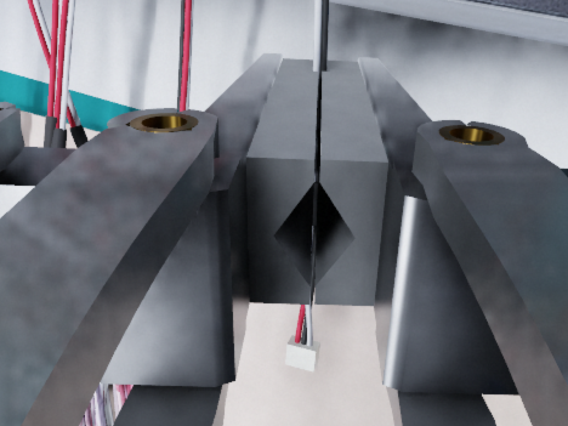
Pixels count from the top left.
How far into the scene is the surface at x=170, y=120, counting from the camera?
5.3cm
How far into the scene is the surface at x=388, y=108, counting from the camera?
7.8cm
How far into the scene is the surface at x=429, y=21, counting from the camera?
12.9cm
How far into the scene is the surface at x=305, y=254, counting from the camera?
7.2cm
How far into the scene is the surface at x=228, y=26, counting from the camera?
14.6cm
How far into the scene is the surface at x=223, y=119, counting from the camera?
7.1cm
